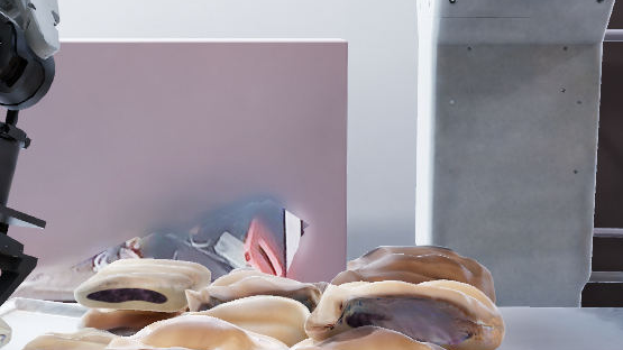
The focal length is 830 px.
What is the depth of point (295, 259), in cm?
205.2
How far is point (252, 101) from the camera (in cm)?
199.0
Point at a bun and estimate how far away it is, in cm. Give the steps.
Position in the image: (459, 314)
Opposite edges: (317, 305), (503, 320)
Apparent size = √((503 - 317)² + (320 - 305)²) = 187 px
Actual size ≈ 11.2 cm
Distance = focal length · actual size / apparent size = 830 · 11.2 / 187 = 49.7 cm
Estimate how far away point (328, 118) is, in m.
1.995
